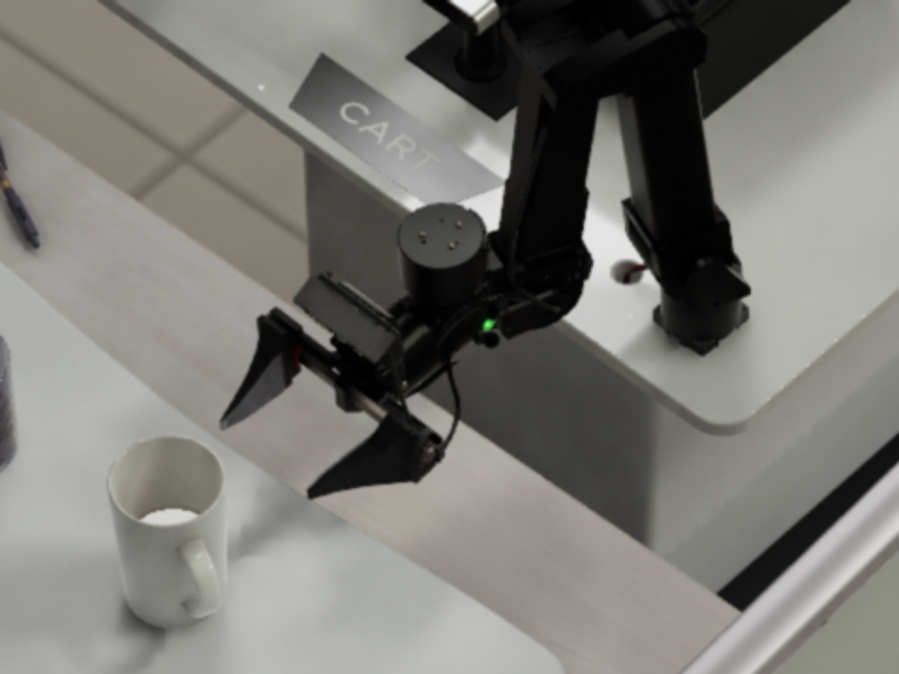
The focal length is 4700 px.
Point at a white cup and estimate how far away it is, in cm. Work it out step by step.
Position in the image: (167, 520)
Endpoints: (167, 434), (167, 628)
Span in the image = 628 − 434 = 194 px
Actual span ≈ 14.5 cm
Distance from the camera = focal length × actual span / span in the image = 4700 × 14.5 / 194 = 351.3 cm
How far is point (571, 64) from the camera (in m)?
3.23
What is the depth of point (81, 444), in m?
3.45
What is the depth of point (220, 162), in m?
4.71
